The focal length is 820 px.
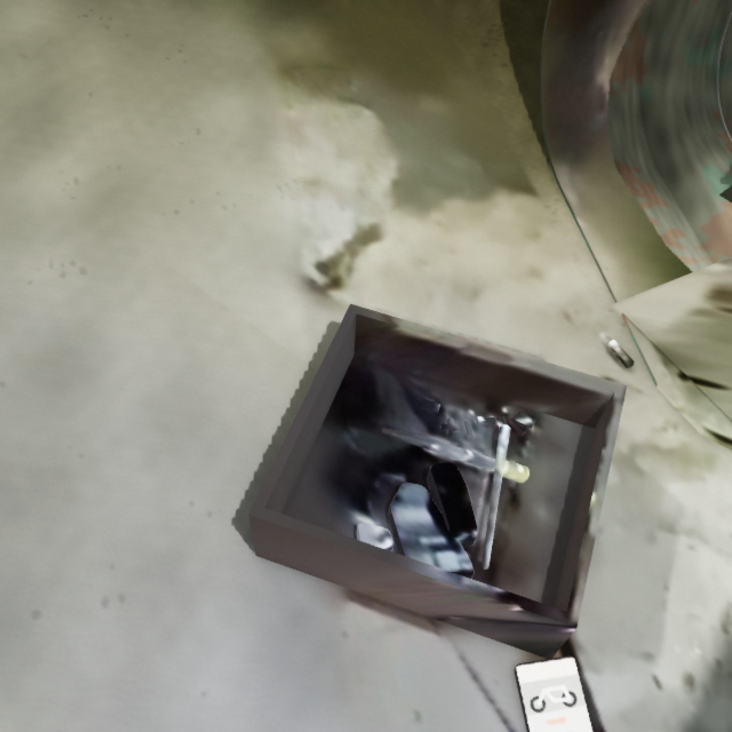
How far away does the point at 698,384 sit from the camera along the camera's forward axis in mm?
1056

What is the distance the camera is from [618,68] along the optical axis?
50.98 inches

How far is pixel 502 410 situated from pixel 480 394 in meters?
0.034

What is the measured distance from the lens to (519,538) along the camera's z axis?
90.8cm

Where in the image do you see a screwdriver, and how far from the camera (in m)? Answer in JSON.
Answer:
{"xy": [451, 450], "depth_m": 0.952}

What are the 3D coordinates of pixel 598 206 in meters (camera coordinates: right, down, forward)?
(0.353, -0.242, 1.242)

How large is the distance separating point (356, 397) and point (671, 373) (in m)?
0.417

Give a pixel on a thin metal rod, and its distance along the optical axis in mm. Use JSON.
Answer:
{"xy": [487, 549], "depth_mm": 890}

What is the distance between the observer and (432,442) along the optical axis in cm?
95.7

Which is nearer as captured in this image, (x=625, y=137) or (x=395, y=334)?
(x=395, y=334)

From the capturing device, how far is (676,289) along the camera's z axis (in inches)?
39.99

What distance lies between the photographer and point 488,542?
0.893 m

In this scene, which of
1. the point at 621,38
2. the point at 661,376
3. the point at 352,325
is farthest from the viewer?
the point at 621,38

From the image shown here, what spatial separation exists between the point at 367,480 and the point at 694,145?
74.5cm

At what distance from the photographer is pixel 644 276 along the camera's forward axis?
1.164 metres

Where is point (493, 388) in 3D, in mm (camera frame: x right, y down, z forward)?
(155, 27, 998)

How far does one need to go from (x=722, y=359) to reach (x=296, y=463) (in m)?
0.533

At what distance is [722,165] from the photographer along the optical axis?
3.988ft

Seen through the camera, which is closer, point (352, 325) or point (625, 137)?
point (352, 325)
